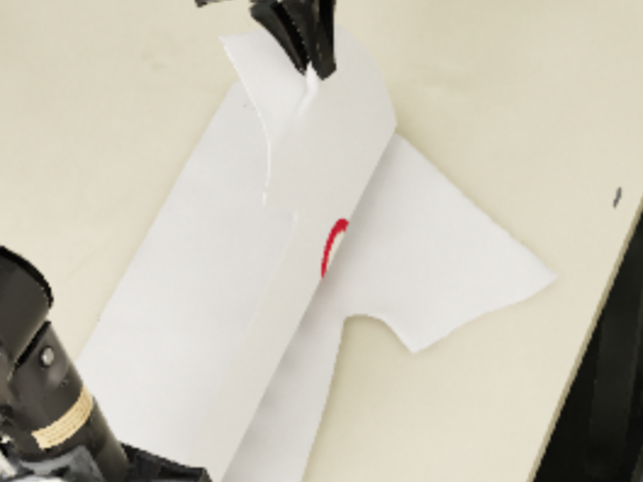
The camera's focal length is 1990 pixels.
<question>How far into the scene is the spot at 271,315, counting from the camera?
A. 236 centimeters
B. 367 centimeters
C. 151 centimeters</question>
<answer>C</answer>
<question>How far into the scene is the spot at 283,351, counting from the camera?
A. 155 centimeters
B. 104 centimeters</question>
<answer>A</answer>
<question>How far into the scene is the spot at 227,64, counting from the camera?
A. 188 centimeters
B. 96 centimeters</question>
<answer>A</answer>
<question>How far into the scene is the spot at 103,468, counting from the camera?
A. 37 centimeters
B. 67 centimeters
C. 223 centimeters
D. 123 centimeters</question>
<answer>D</answer>
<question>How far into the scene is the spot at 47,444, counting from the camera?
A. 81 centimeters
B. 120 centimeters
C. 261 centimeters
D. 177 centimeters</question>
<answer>B</answer>
